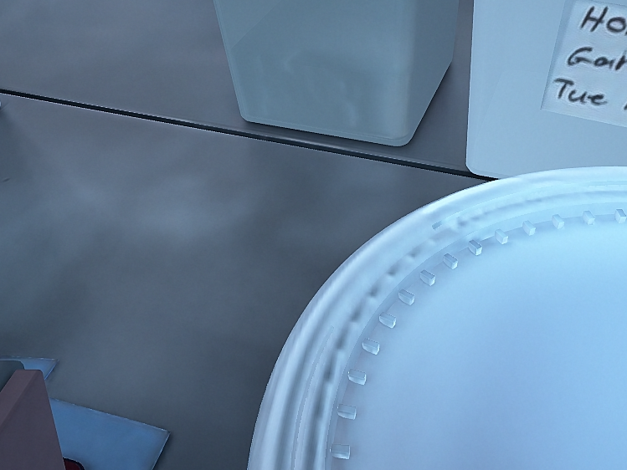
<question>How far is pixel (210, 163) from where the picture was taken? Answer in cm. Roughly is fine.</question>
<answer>The depth is 67 cm.</answer>
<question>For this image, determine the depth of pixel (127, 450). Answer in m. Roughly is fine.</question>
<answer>It's 0.42 m away.</answer>
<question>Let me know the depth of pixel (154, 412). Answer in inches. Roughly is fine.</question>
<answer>Its depth is about 18 in.</answer>
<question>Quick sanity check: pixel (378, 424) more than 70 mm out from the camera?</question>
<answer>yes</answer>
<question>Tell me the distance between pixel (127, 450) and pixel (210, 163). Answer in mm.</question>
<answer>Somewhere around 335 mm.</answer>
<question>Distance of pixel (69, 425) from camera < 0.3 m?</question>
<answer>no</answer>
